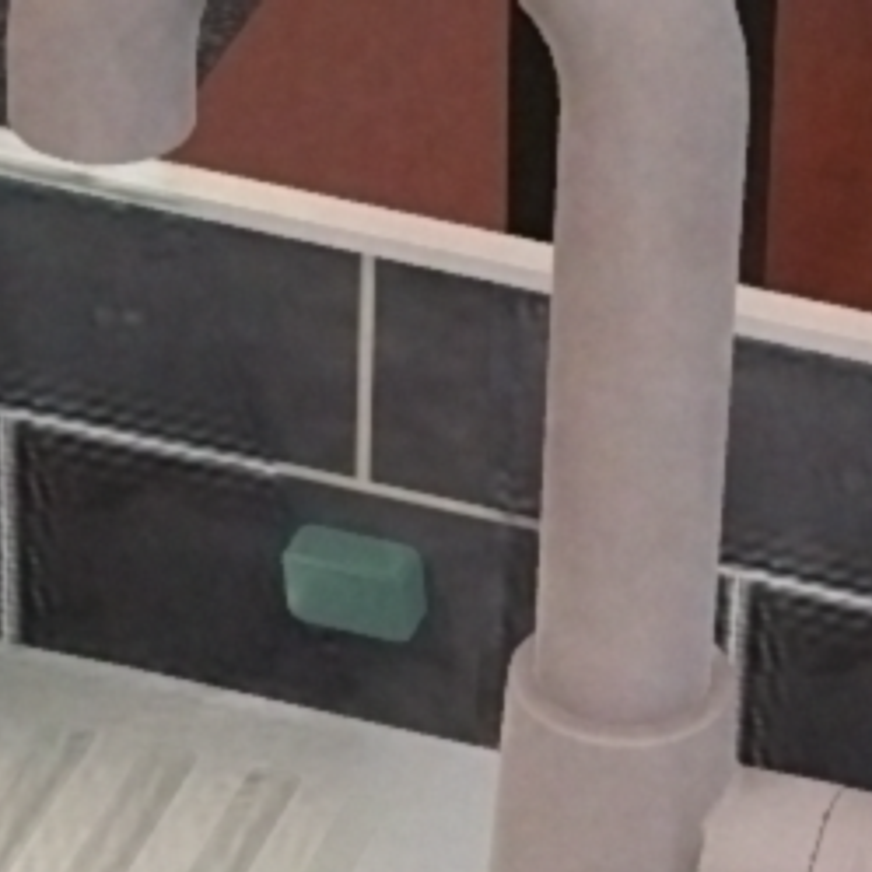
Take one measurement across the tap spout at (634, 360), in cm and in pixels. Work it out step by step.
Real size ≈ 2.6 cm
Edge pixels: (550, 363), (731, 358)
Size in pixels = √((731 − 550)² + (363 − 358)²) = 181 px
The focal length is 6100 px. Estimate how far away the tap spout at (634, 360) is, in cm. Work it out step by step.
Distance from the camera = focal length × real size ÷ size in pixels = 6100 × 2.6 ÷ 181 = 87.6 cm
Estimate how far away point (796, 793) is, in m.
0.93
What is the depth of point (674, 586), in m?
0.90
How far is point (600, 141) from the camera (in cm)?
85.0
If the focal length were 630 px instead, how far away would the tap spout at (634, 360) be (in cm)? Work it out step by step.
Distance from the camera = focal length × real size ÷ size in pixels = 630 × 2.6 ÷ 181 = 9.0 cm
